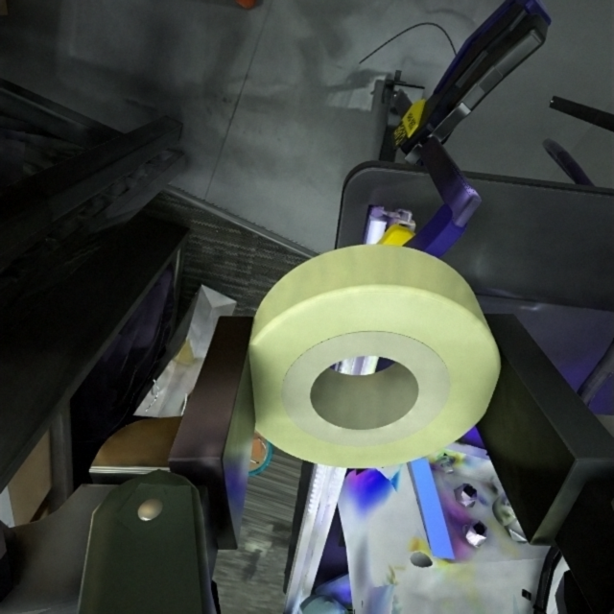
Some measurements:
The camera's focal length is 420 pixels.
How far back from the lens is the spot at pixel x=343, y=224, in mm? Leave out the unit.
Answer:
269
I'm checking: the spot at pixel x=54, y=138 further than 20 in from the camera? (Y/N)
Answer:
Y
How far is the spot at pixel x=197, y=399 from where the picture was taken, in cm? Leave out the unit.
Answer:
6.3
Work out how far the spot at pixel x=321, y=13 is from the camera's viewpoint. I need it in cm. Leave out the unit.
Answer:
93.2
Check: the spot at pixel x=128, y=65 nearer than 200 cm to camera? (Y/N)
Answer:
Y
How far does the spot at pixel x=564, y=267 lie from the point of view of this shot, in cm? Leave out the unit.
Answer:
27.2
